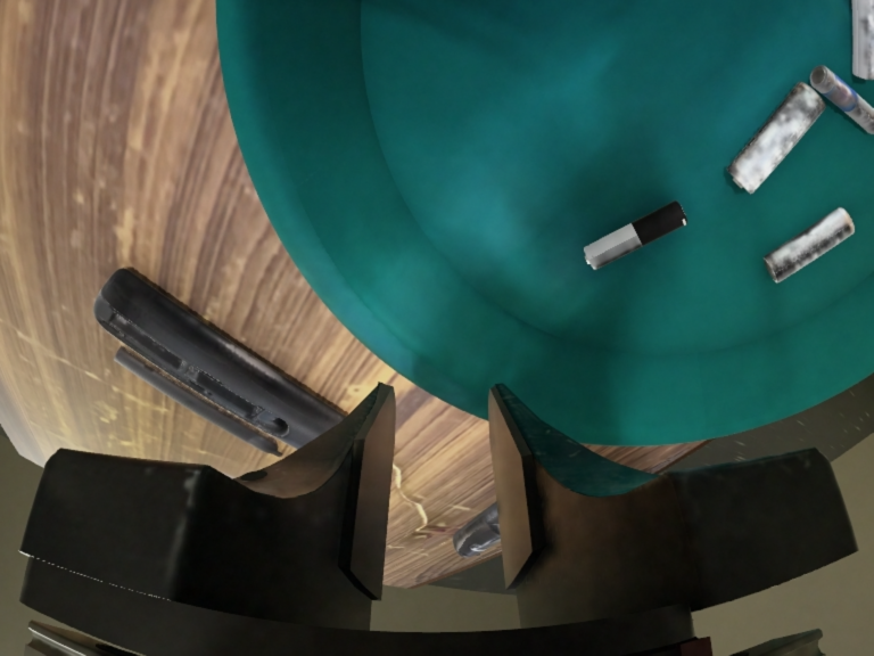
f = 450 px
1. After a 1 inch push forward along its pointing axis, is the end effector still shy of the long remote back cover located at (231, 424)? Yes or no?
yes
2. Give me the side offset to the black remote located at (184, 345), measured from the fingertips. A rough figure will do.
5 inches left
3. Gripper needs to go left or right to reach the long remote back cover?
left
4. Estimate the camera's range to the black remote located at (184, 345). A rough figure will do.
9 inches
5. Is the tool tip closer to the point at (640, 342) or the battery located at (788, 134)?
the point at (640, 342)
